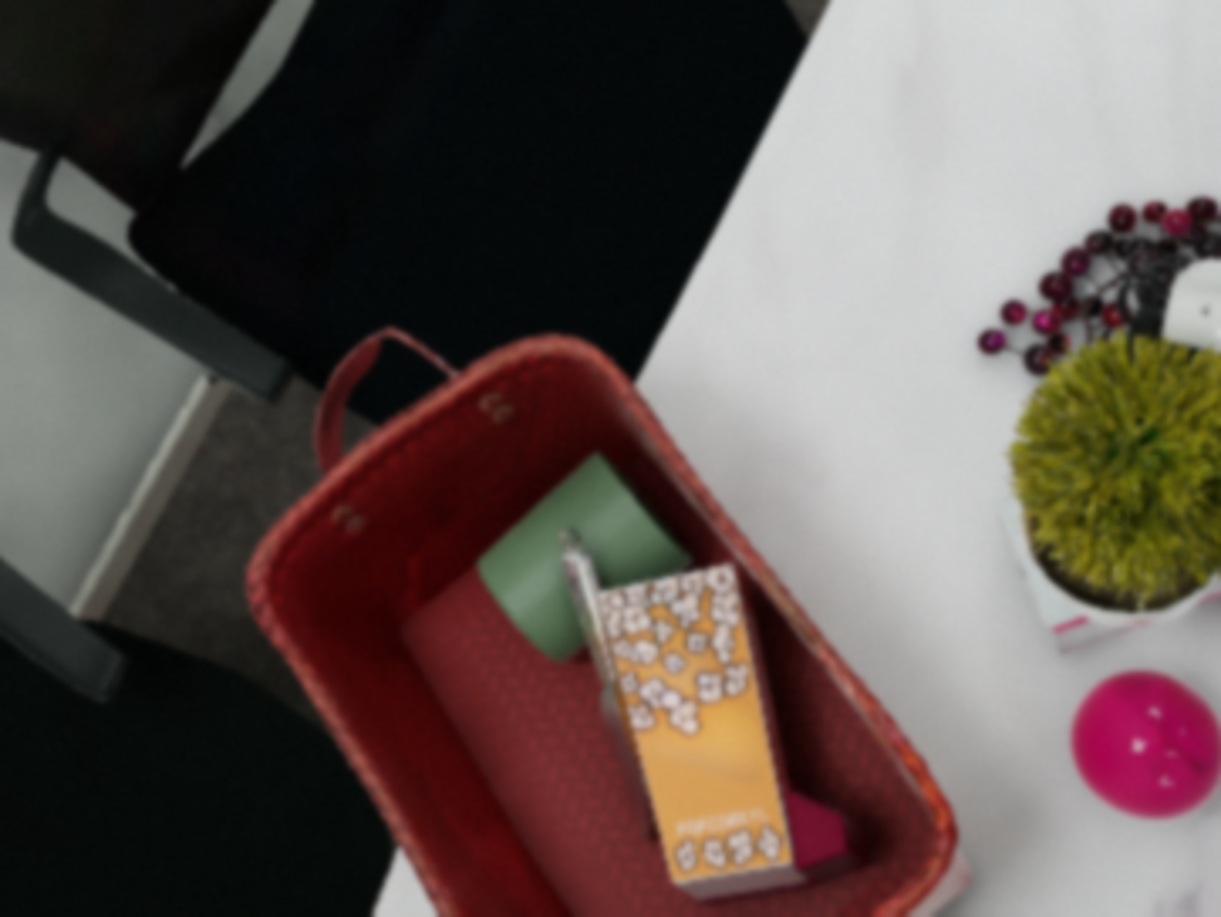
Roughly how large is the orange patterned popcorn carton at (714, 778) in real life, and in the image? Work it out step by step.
Real span ~ 17.7 cm
Opposite edges: (670, 577), (740, 893)
Apparent span = sqrt((740 - 670)**2 + (893 - 577)**2) = 324 px
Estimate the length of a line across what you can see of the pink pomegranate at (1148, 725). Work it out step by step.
Real span ~ 7.6 cm
Opposite edges: (1148, 671), (1148, 819)
Apparent span = 819 - 671 = 148 px
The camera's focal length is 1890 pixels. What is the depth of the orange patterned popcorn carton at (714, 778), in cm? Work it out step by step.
Distance from the camera = focal length * real span / apparent span = 1890 * 17.7 / 324 = 103.2 cm
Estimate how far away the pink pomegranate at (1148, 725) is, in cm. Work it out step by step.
Distance from the camera = focal length * real span / apparent span = 1890 * 7.6 / 148 = 97.1 cm
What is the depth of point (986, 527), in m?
1.130
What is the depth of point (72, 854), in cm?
156.2
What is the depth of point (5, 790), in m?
1.607
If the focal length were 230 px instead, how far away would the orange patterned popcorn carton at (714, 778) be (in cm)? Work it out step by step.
Distance from the camera = focal length * real span / apparent span = 230 * 17.7 / 324 = 12.6 cm
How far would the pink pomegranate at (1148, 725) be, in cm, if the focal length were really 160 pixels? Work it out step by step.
Distance from the camera = focal length * real span / apparent span = 160 * 7.6 / 148 = 8.2 cm
